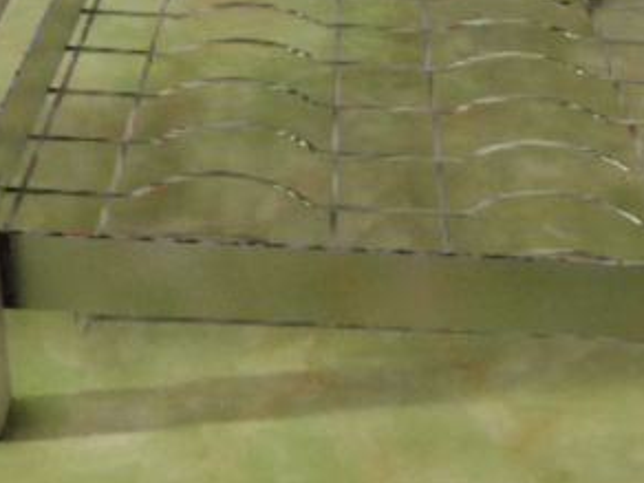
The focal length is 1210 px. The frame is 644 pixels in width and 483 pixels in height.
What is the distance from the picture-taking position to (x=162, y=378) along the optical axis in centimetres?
42.5

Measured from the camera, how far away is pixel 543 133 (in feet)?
1.903

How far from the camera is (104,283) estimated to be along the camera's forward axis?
381mm

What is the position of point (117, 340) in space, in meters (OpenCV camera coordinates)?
(-0.074, 0.036, 0.441)

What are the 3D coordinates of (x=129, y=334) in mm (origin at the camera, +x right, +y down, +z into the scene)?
(-71, 34, 444)

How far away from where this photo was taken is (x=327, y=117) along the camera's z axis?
58.1 centimetres

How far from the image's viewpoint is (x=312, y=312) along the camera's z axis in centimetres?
38.7

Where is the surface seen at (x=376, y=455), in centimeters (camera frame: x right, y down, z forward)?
(1.8, 7.1, 40.0)

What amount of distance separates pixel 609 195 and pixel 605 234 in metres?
0.032

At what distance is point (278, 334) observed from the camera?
0.448 metres

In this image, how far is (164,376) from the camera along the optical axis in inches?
16.79

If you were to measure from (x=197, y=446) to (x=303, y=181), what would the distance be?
0.551 feet

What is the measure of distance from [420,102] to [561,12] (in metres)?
0.144

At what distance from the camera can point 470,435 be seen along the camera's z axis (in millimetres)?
410

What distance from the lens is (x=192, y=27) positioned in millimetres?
652
